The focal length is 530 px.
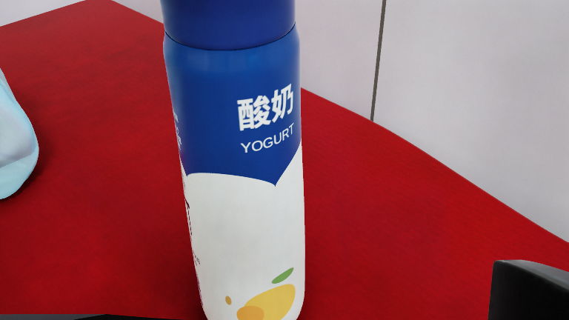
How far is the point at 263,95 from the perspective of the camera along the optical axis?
0.555ft

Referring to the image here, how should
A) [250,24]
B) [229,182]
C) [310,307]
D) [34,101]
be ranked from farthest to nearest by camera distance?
1. [34,101]
2. [310,307]
3. [229,182]
4. [250,24]

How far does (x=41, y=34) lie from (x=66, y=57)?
67 mm

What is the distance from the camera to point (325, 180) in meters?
0.345

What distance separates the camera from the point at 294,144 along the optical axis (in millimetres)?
192

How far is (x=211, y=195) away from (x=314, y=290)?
0.351ft

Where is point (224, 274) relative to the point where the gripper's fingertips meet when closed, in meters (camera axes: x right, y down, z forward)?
(-0.016, 0.018, 0.107)

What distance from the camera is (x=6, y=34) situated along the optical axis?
1.755 ft

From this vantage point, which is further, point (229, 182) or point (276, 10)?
point (229, 182)

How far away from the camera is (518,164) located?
1.101 feet

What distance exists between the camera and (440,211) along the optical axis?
32.0cm

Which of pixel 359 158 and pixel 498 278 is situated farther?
pixel 359 158

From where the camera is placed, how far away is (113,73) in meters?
0.465

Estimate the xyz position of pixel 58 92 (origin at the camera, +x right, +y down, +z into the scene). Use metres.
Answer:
(-0.186, -0.055, 0.440)

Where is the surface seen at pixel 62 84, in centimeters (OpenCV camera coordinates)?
(-18.7, -6.3, 45.1)

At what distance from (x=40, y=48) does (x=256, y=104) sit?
0.414 metres

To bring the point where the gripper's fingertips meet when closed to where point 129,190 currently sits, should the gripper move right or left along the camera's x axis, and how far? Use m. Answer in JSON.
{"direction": "left", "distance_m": 0.091}

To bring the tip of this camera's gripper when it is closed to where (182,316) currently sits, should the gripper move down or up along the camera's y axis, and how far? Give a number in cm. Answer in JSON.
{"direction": "down", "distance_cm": 4.8}

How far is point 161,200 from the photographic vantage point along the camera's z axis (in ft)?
1.090

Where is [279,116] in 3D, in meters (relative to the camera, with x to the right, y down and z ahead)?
(-0.002, -0.014, 0.178)

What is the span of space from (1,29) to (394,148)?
423mm

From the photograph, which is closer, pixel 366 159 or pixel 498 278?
pixel 498 278

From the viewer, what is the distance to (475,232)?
1.002 ft

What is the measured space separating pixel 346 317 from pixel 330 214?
73 mm

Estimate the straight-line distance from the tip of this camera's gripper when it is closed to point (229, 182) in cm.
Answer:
8.2

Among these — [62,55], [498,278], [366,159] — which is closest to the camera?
[498,278]
